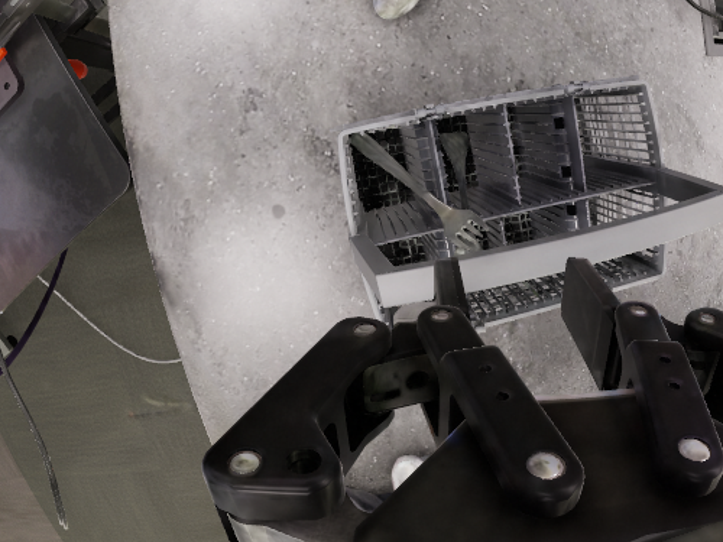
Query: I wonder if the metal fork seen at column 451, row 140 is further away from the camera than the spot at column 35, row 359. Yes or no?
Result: No.
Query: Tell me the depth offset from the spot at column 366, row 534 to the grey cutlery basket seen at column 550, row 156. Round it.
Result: ~29 cm.
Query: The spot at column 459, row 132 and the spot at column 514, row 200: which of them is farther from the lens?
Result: The spot at column 459, row 132.
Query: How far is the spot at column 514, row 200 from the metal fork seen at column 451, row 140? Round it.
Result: ~9 cm.
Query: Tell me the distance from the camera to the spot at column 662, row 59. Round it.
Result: ~40 cm.
